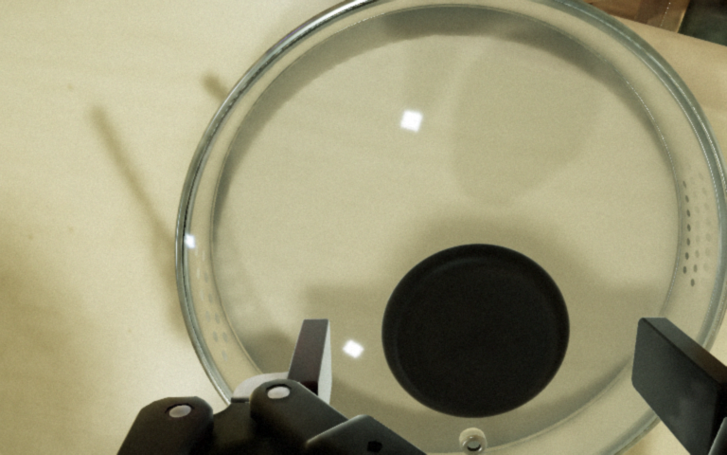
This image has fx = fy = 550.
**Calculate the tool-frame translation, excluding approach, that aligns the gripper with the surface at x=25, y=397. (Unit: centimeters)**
Left by 19.3 cm / down by 6.9 cm.

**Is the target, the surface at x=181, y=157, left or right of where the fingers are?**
Left.

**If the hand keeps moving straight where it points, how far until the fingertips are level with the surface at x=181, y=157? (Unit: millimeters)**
70 mm.

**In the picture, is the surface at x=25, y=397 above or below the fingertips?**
Below.

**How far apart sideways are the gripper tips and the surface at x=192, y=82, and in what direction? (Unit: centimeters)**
Left by 10.3 cm.

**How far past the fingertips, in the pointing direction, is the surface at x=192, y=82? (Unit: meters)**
0.070 m.

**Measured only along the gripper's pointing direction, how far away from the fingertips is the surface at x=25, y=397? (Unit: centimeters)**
7.1 cm.

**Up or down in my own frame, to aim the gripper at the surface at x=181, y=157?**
Up.

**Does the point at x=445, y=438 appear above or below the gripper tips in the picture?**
Below.

